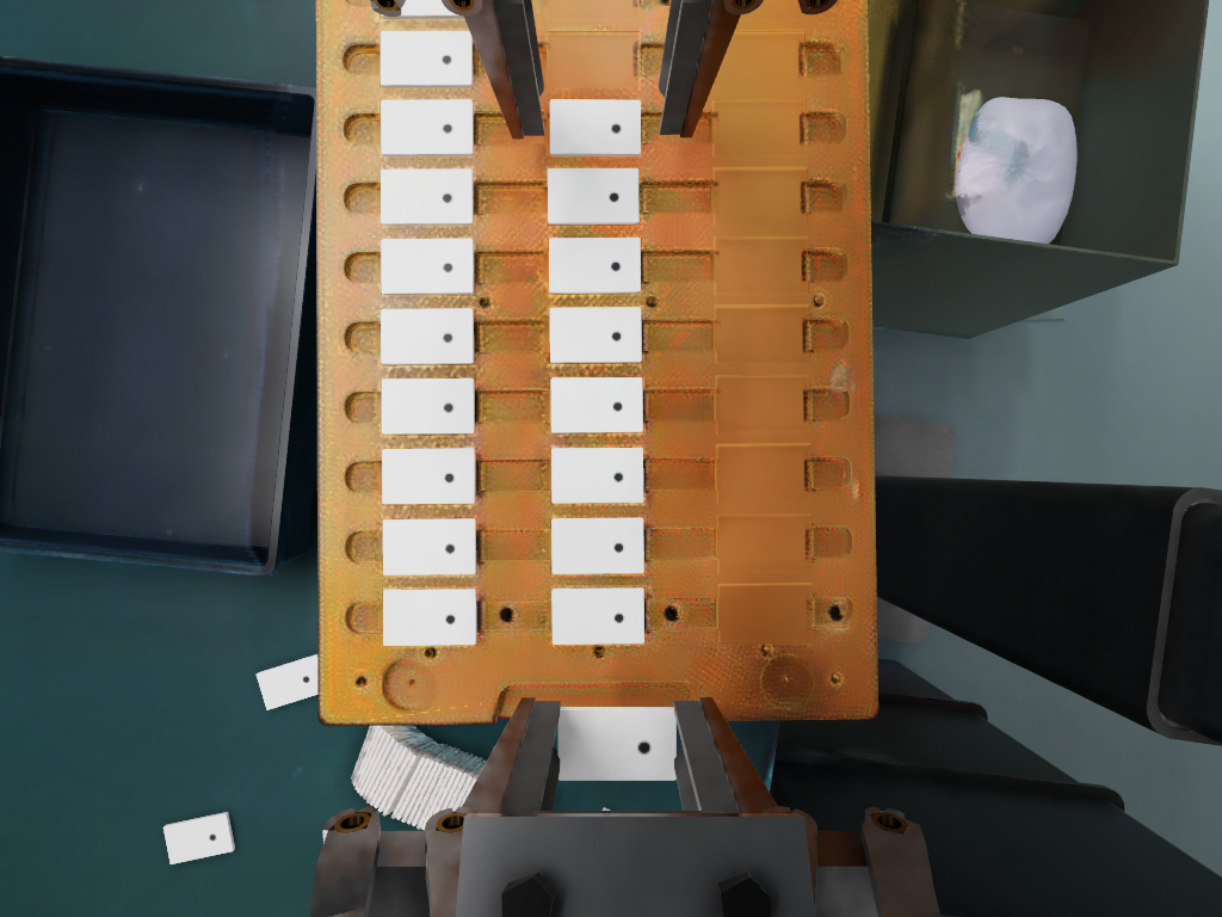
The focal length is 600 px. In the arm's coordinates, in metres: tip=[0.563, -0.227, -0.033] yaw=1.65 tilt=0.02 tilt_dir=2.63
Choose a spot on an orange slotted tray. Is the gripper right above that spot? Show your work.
Orange slotted tray: at (795, 548)
Going straight down, the gripper lands at: (614, 674)
Offset right in the picture ≈ 0.070 m
Offset up in the picture ≈ 0.048 m
Picture right, in the arm's axes = (cos(yaw), sin(yaw)) = (cos(1.65), sin(1.65)) = (-0.079, 0.997)
Picture up, in the arm's axes = (-sin(yaw), cos(yaw)) = (-0.997, -0.079)
Move = offset right × picture right + offset up × picture up = 0.070 × (-0.079, 0.997) + 0.048 × (-0.997, -0.079) = (-0.053, 0.066) m
Target = tip + move = (0.563, -0.227) + (-0.053, 0.066) = (0.510, -0.161) m
Distance to move = √((-0.053)² + 0.066²) = 0.085 m
Lined up (within 0.02 m)? 0.085 ≥ 0.02, so no
